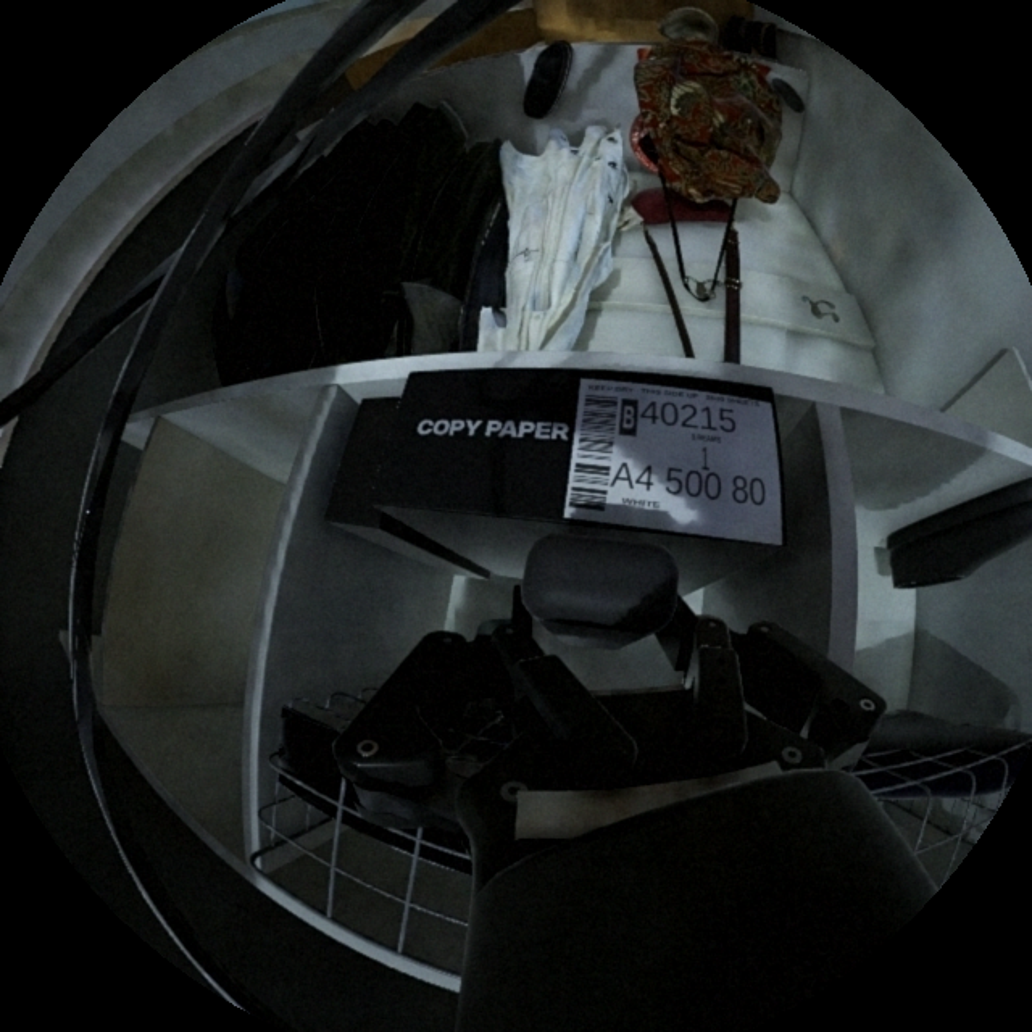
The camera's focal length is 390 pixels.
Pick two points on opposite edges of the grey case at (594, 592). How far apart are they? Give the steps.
Physical size ~ 5.0 cm
Endpoints: (520, 584), (677, 601)
Apparent size = sqrt((677 - 520)**2 + (601 - 584)**2) = 158 px
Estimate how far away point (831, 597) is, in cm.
14.8
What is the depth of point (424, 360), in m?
0.244
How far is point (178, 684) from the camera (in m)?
0.383
